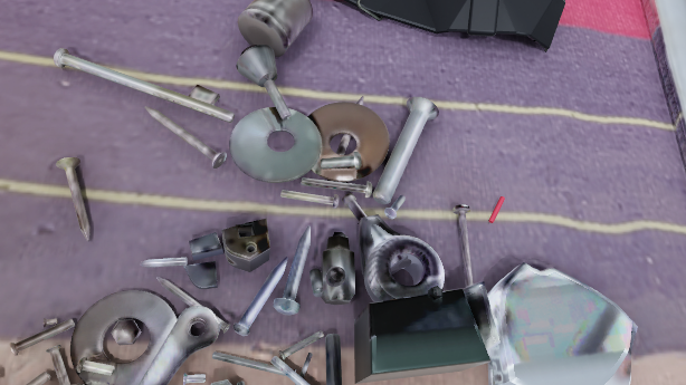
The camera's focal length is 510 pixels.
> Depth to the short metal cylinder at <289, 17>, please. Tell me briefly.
Close to 6.7 inches.
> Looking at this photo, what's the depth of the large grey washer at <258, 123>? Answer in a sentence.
The depth is 6.5 inches.
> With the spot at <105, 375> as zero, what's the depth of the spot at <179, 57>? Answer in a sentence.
The spot at <179, 57> is farther by 1.8 inches.
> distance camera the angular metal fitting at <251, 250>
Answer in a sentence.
The angular metal fitting at <251, 250> sits about 5.6 inches away.
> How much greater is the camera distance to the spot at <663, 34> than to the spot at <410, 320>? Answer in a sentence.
My estimate is 3.3 inches.
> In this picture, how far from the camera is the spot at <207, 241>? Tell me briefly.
5.6 inches or so.
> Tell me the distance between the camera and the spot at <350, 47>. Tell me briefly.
7.4 inches or so.
